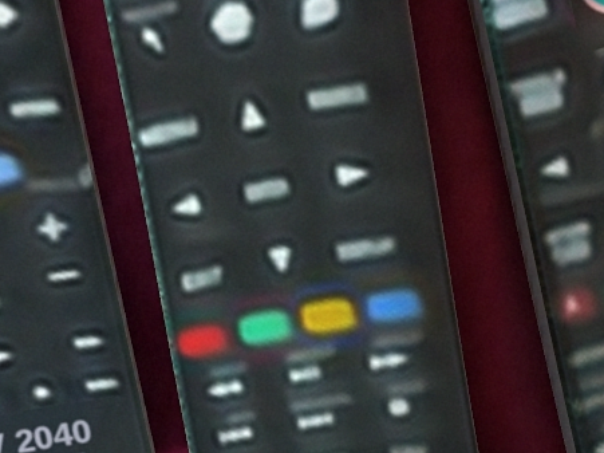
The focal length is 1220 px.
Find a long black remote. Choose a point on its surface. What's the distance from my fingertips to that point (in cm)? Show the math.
Where the fingertips would meet: at (234, 157), depth: about 7.8 cm
Long black remote: at (331, 306), depth: about 19.4 cm
Ahead = object depth - fingertip depth = 19.4 - 7.8 = 11.6 cm
Right of the fingertips: about 1.9 cm
Down from the fingertips: about 1.6 cm
Straight-line distance = sqrt(ahead^2 + right^2 + down^2) = sqrt(11.6^2 + 1.9^2 + 1.6^2) = 11.9 cm
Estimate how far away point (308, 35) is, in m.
0.18
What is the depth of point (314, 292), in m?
0.19
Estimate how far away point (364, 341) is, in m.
0.20
